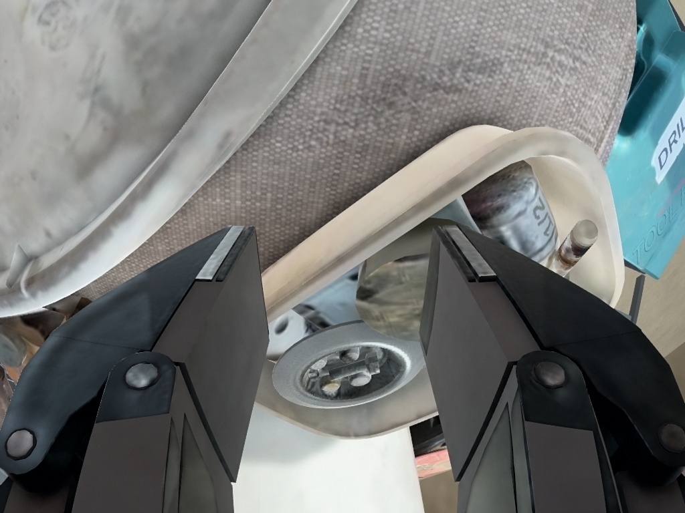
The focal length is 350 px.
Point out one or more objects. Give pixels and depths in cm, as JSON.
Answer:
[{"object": "drain strainer", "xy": [315, 371], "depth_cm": 14.2}]

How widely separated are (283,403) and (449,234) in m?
0.122

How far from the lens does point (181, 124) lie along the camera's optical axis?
9.9cm

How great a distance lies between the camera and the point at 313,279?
0.319 feet

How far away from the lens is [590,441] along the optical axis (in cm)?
2.3

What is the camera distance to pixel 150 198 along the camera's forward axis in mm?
94

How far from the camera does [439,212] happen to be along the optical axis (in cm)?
10.0

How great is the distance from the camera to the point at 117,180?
0.107 metres

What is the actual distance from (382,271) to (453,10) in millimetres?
84

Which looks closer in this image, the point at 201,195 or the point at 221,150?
the point at 221,150

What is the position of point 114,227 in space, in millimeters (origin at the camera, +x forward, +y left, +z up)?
(98, 74, 9)

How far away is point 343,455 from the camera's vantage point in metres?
0.182

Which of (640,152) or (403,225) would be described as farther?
(640,152)

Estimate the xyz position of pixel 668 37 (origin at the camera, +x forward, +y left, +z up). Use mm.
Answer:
(223, -373, 251)

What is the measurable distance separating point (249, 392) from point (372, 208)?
0.072 metres

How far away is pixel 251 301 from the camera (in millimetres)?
63

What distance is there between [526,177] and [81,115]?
0.150 metres

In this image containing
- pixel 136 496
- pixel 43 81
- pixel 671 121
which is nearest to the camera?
pixel 136 496
